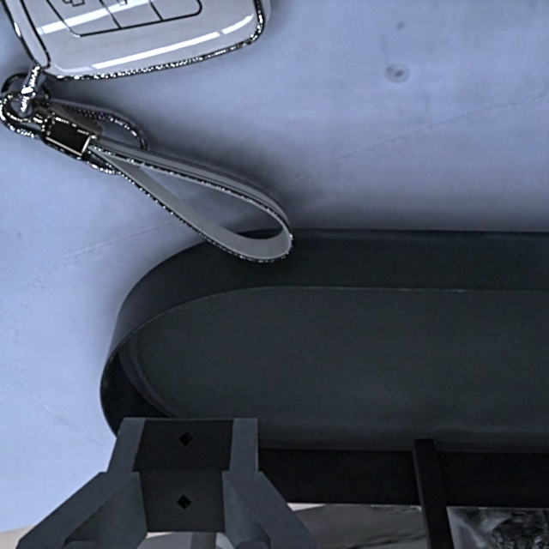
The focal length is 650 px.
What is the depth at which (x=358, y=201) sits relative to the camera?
9.05 inches

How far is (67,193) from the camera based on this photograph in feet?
0.752

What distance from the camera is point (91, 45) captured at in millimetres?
173

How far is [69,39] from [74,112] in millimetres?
31

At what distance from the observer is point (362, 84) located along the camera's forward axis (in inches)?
7.80

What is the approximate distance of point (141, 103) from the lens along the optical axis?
0.204 m

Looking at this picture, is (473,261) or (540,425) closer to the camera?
(473,261)

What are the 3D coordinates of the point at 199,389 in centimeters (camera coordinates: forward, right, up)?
(30.7, -3.5, -5.4)

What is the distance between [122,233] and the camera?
0.794ft

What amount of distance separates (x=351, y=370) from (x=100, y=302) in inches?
4.48

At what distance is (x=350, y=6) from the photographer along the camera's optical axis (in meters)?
0.181

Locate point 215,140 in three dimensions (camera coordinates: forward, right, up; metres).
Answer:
(0.213, -0.019, 0.044)

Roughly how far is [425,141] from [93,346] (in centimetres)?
16.8

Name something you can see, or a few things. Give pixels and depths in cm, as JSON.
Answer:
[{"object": "white key fob", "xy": [89, 45], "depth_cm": 17.3}]

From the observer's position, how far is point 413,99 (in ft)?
0.661

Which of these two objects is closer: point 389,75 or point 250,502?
point 250,502

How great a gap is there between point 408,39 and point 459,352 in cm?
14.6

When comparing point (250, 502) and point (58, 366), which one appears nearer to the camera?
point (250, 502)
